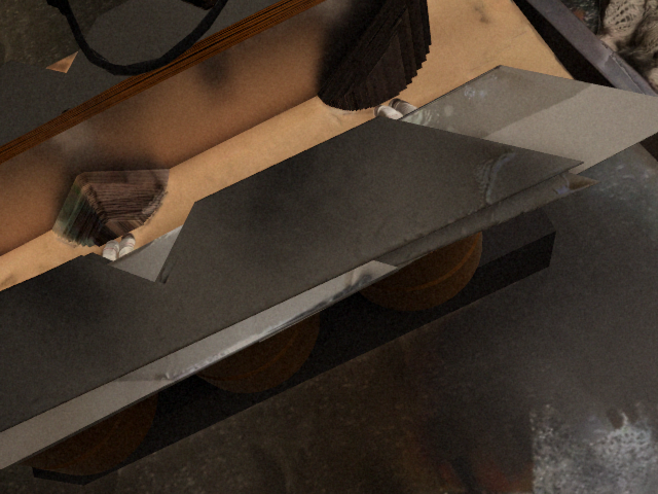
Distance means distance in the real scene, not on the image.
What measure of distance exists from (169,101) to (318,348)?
47.7 centimetres

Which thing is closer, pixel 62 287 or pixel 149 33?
pixel 62 287

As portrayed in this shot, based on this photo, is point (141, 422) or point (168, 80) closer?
point (168, 80)

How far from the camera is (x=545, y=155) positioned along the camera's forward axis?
45.0 cm

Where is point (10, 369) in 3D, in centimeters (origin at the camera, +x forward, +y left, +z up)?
(46.9, 20.3, -7.8)

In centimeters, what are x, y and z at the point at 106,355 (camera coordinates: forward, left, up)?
(45.9, 13.9, -6.8)

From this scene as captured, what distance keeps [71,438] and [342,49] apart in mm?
492

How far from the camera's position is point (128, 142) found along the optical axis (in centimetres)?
51.1

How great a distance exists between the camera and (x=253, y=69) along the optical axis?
50.1 centimetres

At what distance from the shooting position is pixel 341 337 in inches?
35.54

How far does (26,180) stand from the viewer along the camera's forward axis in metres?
0.499

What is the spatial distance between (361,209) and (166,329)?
14.3 cm

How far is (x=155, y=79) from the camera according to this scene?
475mm

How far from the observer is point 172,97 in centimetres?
49.1

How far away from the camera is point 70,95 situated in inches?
23.61

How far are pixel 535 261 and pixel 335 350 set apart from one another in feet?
0.926

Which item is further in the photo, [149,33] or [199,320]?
[149,33]

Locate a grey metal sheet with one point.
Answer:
(536, 200)
